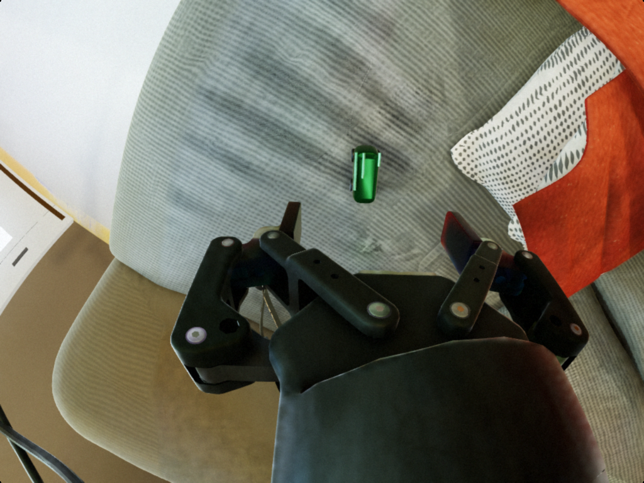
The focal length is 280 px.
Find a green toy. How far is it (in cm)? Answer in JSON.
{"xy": [365, 158], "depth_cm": 24.7}
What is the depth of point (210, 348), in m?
0.065
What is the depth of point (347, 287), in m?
0.080
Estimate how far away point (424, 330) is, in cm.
7.5
